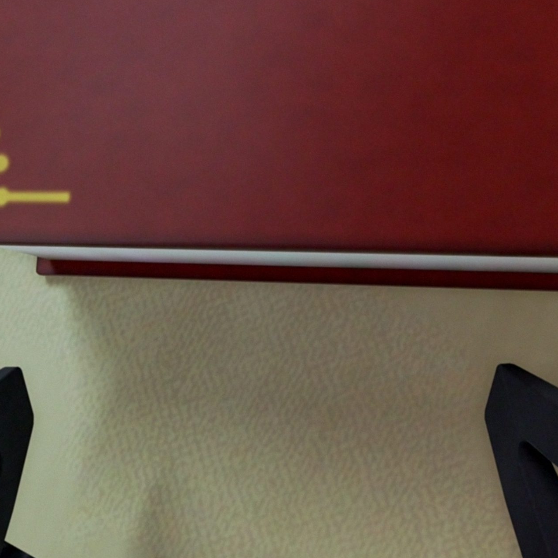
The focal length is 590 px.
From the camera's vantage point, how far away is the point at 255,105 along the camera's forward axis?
0.293 feet

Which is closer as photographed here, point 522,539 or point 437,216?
point 437,216

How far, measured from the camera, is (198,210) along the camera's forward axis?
3.51 inches

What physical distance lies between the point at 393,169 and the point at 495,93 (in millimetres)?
18

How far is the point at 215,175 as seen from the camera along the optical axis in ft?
0.293

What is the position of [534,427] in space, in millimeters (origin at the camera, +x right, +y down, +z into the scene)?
(42, 25, 98)

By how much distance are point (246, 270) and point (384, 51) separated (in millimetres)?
67

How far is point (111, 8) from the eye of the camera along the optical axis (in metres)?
0.095

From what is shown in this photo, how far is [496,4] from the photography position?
0.277 feet

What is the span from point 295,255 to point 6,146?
0.057 meters

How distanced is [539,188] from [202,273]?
8.3 centimetres

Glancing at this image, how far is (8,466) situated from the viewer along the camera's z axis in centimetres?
10.3

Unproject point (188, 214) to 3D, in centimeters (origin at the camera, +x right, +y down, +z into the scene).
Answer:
(-1.4, -1.0, 8.9)

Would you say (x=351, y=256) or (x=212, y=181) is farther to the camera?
(x=351, y=256)

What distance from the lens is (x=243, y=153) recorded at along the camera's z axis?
8.9cm

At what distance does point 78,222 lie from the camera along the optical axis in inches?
3.64

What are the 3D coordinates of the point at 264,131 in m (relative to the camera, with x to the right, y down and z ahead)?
(-0.002, -0.022, 0.089)

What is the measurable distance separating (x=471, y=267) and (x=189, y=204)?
0.066 m

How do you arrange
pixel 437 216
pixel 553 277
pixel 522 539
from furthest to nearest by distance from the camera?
pixel 553 277 → pixel 522 539 → pixel 437 216

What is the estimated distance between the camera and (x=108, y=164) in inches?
3.65

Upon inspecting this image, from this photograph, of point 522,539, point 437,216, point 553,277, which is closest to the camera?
point 437,216

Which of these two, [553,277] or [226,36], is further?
[553,277]

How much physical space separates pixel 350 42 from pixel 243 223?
0.103ft
